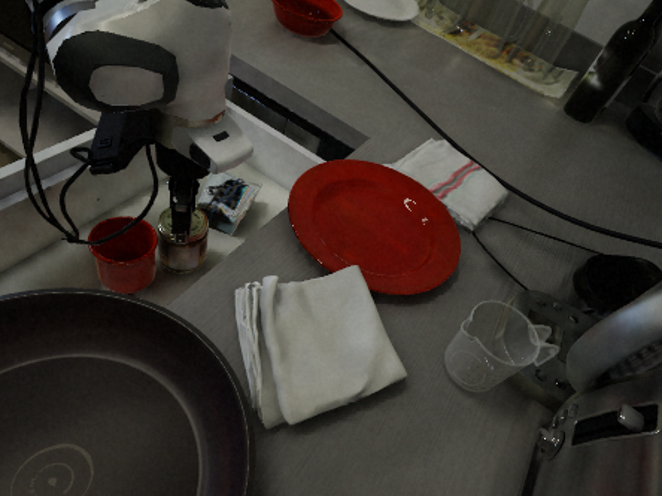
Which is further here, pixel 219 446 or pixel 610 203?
pixel 610 203

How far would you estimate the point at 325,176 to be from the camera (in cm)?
70.0

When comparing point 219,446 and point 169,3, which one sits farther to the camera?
point 169,3

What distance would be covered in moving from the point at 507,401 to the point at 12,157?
1964mm

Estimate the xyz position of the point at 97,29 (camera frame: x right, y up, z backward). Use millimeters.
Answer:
(-212, 199, -434)

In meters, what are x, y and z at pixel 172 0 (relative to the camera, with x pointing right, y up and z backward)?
(-0.149, 0.232, -0.447)

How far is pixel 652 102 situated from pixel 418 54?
2.197ft

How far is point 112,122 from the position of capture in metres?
0.567

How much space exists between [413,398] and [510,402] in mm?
126

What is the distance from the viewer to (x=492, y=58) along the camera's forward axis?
122.8 cm

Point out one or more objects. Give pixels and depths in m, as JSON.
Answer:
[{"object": "white tea towel", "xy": [340, 341], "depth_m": 0.497}, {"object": "clear plastic measuring cup", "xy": [498, 326], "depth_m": 0.545}, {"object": "black coffee maker", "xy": [644, 131], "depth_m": 1.111}, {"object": "red plate", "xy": [354, 195], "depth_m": 0.714}]

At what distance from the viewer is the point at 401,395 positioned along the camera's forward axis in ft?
1.681

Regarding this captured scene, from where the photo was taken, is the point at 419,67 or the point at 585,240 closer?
the point at 585,240

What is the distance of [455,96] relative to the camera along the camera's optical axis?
1034 millimetres

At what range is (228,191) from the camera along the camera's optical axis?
827 millimetres

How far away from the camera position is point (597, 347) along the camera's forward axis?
1.436 ft

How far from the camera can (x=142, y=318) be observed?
447mm

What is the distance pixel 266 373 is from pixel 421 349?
0.208 meters
